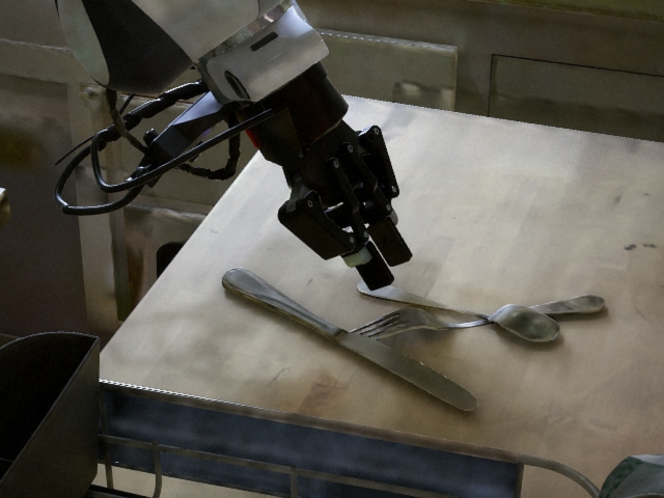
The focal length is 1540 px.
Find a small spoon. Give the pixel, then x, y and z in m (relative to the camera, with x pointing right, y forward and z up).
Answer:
(529, 326), at (0.146, 1.141, -0.057)

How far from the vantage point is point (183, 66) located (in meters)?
1.00

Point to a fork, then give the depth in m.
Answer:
(418, 314), 1.150 m

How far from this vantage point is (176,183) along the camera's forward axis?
2.08 metres

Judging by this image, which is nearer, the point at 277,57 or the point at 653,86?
the point at 277,57

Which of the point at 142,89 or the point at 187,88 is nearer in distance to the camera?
the point at 142,89

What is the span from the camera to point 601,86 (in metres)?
1.84

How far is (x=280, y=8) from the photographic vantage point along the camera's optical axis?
1099mm

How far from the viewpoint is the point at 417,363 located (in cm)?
110.9

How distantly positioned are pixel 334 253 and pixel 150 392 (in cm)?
28.3

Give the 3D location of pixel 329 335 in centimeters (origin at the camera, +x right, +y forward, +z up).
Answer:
(-0.2, 114.2, -6.4)

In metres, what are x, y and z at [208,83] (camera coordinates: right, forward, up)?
(-0.090, 1.123, 0.121)

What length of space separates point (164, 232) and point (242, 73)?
1082 millimetres

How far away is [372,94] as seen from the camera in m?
1.91

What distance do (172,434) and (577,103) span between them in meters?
1.06

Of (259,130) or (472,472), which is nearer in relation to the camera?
(472,472)

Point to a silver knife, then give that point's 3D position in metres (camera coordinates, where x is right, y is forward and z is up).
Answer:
(396, 360), at (0.047, 1.114, -0.081)

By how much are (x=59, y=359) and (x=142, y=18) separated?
0.735 feet

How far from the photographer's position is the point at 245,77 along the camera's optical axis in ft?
3.45

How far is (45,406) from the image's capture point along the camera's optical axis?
0.91m
